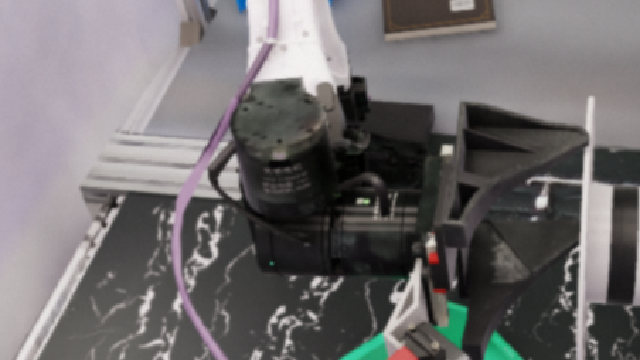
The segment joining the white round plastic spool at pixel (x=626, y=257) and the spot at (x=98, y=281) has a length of 25 inches.
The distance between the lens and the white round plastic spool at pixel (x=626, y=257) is 25 inches.
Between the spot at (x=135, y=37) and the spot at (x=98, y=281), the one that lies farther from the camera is the spot at (x=135, y=37).
